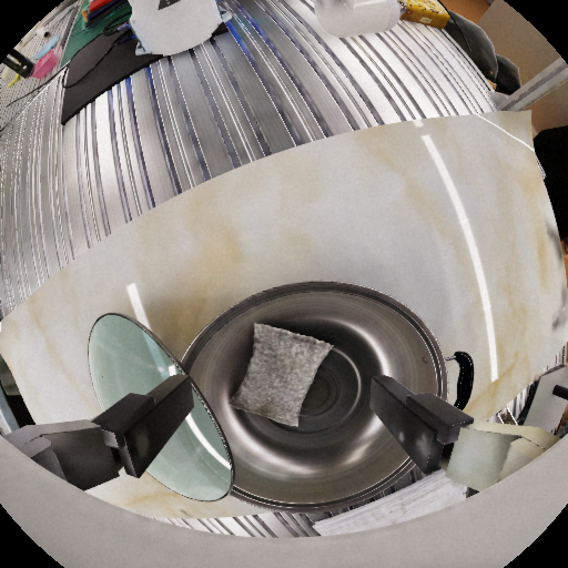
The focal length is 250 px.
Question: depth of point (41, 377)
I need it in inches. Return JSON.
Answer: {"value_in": 11.3}

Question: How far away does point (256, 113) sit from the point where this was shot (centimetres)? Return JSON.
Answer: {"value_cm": 26.6}

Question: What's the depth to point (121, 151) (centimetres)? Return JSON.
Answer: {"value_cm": 27.0}

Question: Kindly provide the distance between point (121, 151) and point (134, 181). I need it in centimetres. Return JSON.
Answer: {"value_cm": 6.5}

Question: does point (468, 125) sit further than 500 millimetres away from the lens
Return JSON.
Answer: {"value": false}

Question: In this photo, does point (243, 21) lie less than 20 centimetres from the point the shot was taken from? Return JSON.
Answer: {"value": false}

